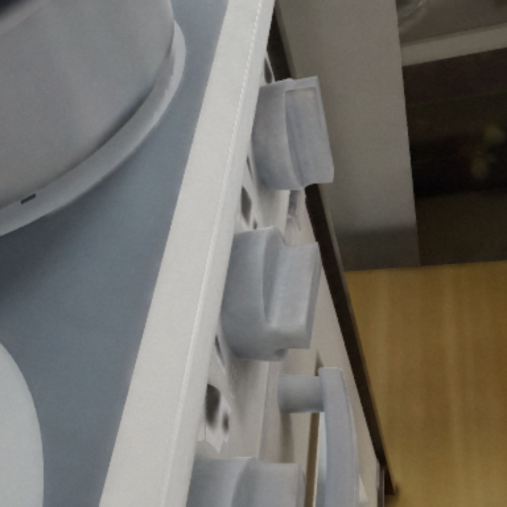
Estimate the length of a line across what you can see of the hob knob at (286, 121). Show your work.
Actual span ≈ 3.9 cm
Edges: (279, 80), (298, 189)
Span in pixels = sqrt((298 - 279)^2 + (189 - 80)^2) = 111 px
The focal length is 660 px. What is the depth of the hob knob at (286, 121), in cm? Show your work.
Distance = focal length * actual span / span in pixels = 660 * 3.9 / 111 = 23.2 cm
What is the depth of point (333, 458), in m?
0.220
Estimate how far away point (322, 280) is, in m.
0.346
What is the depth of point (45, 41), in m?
0.138
